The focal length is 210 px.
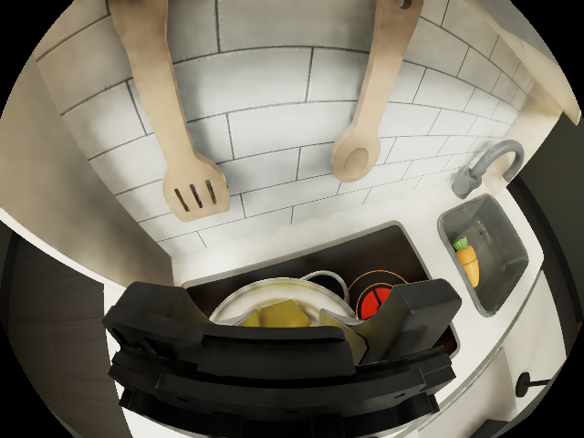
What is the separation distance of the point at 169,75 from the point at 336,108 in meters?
0.107

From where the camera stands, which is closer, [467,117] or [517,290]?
[467,117]

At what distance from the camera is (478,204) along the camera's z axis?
30.6 centimetres

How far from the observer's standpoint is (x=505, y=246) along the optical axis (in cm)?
28.0

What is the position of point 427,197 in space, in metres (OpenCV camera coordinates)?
(0.212, -0.034, 0.286)

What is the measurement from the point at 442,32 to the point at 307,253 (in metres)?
0.241

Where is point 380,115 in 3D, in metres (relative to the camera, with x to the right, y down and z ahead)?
(0.055, -0.065, 0.114)

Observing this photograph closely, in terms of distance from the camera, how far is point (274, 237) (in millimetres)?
235

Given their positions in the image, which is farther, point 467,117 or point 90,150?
point 467,117

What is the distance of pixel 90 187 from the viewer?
0.089 metres

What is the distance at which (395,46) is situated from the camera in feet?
0.246

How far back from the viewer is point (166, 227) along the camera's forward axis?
17.0 cm

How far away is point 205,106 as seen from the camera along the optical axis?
3.92 inches

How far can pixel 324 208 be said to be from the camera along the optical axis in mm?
240

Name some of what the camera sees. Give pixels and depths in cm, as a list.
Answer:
- tap spout (513,168): 23.0 cm
- wooden spoon (392,34): 6.9 cm
- wooden slotted spatula (163,106): 7.0 cm

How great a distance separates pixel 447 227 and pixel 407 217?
4.60 inches

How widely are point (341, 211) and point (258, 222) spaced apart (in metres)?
0.106

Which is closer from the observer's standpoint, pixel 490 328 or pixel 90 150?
pixel 90 150
